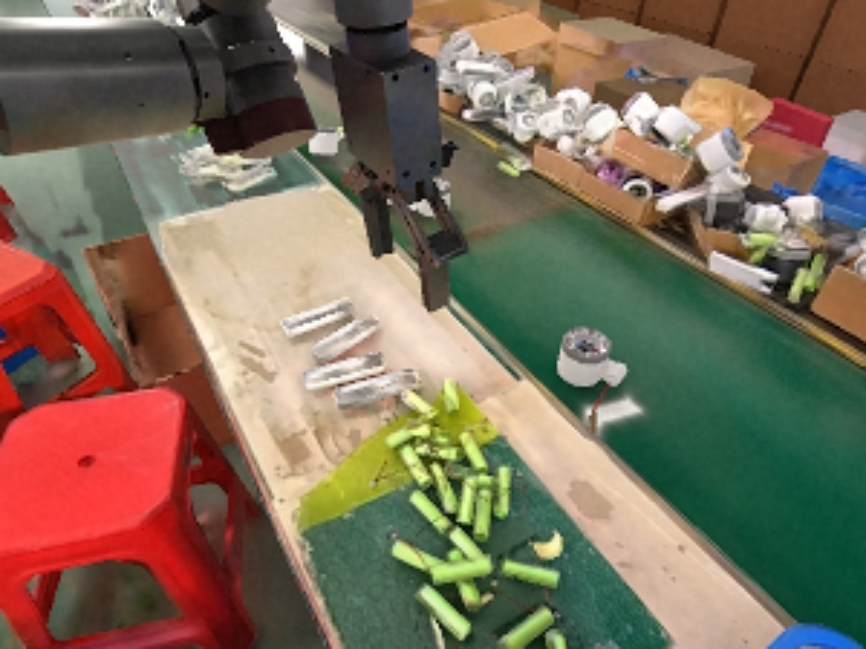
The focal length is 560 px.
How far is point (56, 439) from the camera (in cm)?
93.7
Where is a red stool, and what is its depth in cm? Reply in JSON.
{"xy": [67, 509], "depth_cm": 84.3}
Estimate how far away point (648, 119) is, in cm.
102.7
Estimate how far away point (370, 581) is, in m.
0.49
